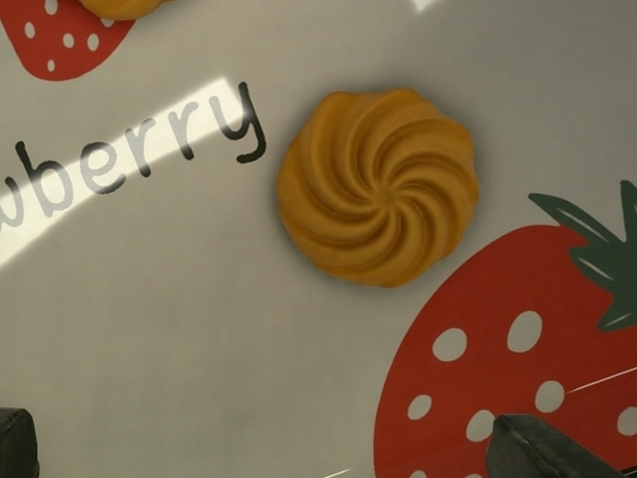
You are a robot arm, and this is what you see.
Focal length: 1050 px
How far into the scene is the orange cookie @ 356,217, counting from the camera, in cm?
Approximately 21.2 cm.

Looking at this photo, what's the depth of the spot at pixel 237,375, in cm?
Approximately 23.3 cm.

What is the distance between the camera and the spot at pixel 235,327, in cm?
Approximately 23.1 cm.

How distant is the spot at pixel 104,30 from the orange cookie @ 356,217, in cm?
Approximately 6.7 cm.

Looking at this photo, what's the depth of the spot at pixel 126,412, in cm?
Approximately 23.4 cm.

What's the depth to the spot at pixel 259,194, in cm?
Approximately 22.7 cm.

